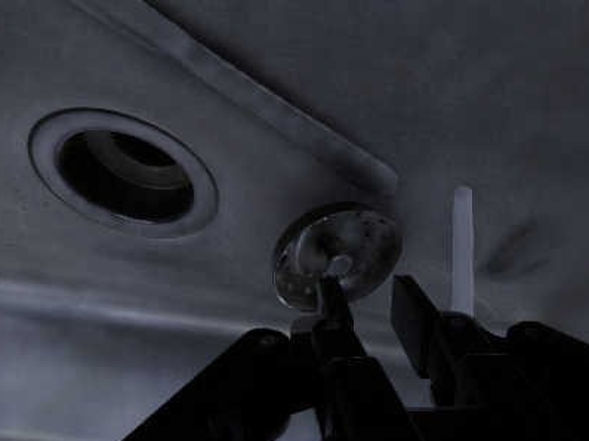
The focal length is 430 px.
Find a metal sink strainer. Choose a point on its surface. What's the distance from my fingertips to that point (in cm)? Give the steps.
Where the fingertips would meet: pixel (365, 299), depth ≈ 16.9 cm
Metal sink strainer: pixel (311, 238), depth ≈ 25.0 cm
Ahead = object depth - fingertip depth = 25.0 - 16.9 = 8.1 cm
Right of the fingertips ≈ -1.9 cm
Down from the fingertips ≈ -1.9 cm
Total distance = √(ahead² + right² + down²) = √(8.1² + (-1.9)² + (-1.9)²) = 8.5 cm
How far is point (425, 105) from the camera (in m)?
0.192
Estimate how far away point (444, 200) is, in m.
0.237
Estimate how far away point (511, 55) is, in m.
0.168
